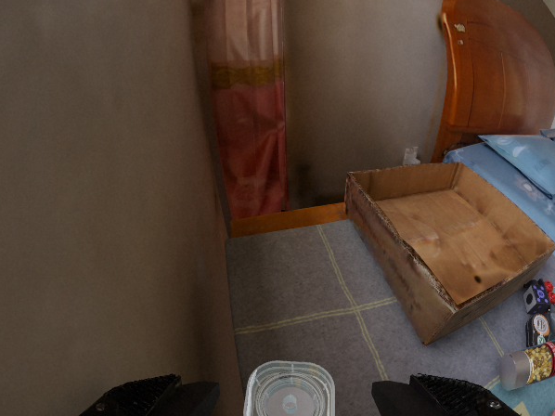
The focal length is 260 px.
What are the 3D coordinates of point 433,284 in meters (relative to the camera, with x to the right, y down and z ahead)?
(0.144, 0.069, 0.206)

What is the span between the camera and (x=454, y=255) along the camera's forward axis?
0.991ft

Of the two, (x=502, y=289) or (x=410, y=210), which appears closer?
(x=502, y=289)

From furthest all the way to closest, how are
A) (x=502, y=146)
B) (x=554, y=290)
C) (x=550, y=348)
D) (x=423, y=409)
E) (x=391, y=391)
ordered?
(x=502, y=146), (x=554, y=290), (x=550, y=348), (x=391, y=391), (x=423, y=409)

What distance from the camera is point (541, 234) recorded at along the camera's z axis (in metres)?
0.242

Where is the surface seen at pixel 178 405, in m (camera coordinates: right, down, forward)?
(-0.043, 0.081, 0.083)

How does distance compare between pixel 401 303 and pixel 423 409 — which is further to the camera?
pixel 401 303

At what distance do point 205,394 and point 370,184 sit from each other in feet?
1.194

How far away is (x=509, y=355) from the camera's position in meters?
0.163

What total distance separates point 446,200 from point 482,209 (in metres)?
0.070

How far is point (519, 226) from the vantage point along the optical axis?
28.6 cm

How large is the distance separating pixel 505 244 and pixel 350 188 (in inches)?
10.92

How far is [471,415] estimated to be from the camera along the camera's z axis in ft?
0.177

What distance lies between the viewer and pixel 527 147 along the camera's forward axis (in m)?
0.756

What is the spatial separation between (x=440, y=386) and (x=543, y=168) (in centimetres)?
114.7

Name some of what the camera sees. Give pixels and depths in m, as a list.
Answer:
- brown cardboard box (488,248): 0.305 m
- blue floral pillow (546,156): 0.695 m
- clear plastic container (305,392): 0.173 m

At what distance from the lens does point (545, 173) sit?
0.636m

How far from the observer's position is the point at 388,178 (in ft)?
1.286
